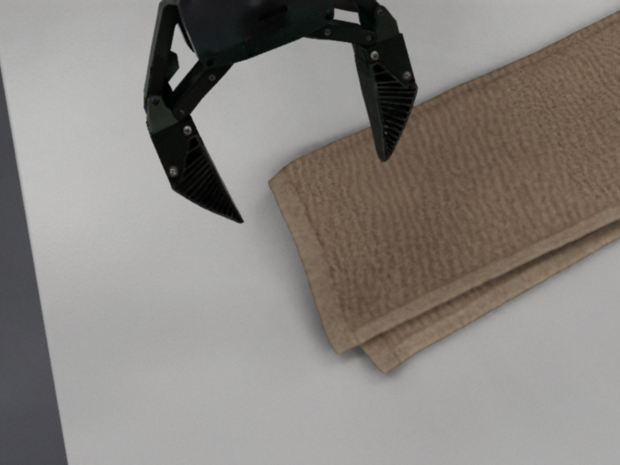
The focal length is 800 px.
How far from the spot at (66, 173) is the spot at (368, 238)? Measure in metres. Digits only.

0.247

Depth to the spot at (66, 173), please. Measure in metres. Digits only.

0.645

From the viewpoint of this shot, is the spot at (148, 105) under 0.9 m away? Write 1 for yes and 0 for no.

1

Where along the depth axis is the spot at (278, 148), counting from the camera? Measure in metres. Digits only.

0.649

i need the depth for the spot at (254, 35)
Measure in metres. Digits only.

0.425

